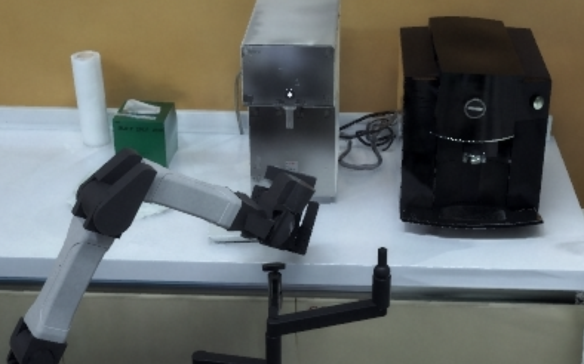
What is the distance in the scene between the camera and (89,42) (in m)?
2.578

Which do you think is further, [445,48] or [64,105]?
[64,105]

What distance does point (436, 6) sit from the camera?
248.1 cm

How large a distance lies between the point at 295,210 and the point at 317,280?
266 mm

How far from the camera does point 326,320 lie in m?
1.616

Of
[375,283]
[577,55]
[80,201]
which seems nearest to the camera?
[375,283]

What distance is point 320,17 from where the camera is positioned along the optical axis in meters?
2.195

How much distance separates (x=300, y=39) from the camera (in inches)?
81.60

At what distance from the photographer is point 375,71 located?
8.407 ft

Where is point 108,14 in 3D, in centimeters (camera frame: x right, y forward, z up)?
(-42.1, 254.3, 38.8)

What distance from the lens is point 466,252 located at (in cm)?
211.9

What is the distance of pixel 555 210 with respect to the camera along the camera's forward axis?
2.267 metres

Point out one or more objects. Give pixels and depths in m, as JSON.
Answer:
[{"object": "black coffee machine", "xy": [446, 172], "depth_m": 2.177}, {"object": "white paper towel roll", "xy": [82, 62], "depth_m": 2.465}]

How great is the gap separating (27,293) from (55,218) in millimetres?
169

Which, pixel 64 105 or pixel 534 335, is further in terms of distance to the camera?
pixel 64 105

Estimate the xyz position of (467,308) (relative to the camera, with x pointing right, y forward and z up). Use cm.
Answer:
(34.3, 212.3, -24.8)

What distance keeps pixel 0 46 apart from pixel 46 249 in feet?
2.201

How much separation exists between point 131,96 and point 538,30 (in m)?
0.972
